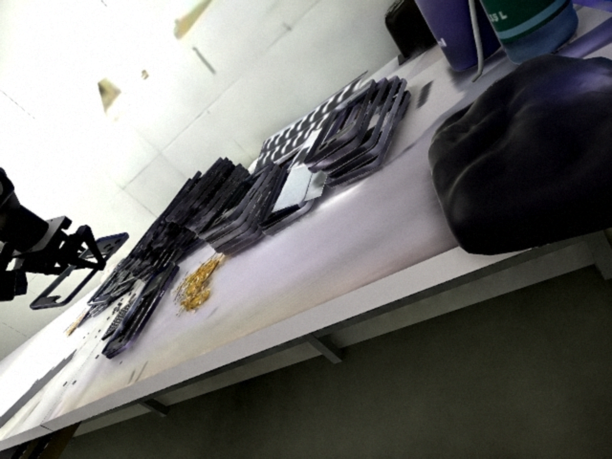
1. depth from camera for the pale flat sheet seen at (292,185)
It's 0.503 m away.
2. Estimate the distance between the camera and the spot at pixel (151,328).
The camera is 0.538 m from the spot at pixel (151,328).
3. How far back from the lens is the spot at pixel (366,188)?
Its depth is about 0.377 m.
